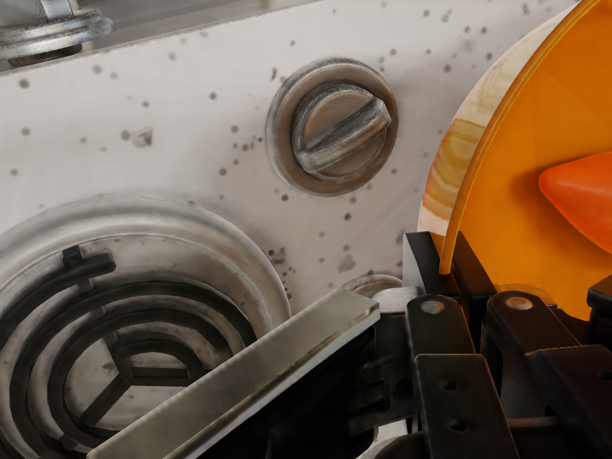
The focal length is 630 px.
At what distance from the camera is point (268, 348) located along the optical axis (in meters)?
0.106

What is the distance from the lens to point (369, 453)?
31.3cm

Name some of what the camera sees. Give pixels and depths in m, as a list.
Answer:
- silver stove knob [331,143]: 0.226 m

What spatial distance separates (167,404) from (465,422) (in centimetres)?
4.3

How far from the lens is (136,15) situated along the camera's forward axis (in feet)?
1.254

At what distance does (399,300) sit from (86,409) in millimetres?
154

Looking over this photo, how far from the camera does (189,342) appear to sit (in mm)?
246

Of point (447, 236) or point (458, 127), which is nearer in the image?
point (447, 236)

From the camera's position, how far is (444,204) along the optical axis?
15.1 centimetres

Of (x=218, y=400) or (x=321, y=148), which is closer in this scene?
(x=218, y=400)

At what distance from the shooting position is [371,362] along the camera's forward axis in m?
0.118

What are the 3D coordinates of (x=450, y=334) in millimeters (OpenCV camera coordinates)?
(26, 19, 115)

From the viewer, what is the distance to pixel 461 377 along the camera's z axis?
0.097m

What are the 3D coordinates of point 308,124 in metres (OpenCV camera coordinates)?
(0.001, -0.038, 0.228)

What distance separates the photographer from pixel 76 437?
0.753 feet

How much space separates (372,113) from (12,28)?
0.132 metres

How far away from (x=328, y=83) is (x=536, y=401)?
0.504 feet

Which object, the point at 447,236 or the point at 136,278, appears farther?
the point at 136,278
